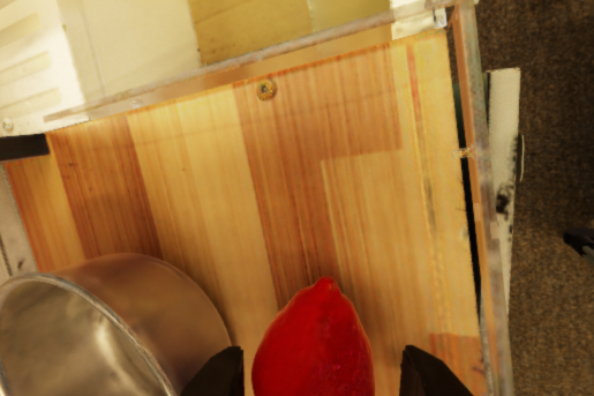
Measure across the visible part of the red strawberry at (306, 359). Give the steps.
Actual span ≈ 3.9 cm
Edges: (253, 359), (372, 359)
Span in the image = 372 - 253 = 119 px
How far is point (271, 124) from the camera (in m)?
0.119
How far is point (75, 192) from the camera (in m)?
0.168
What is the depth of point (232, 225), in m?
0.134
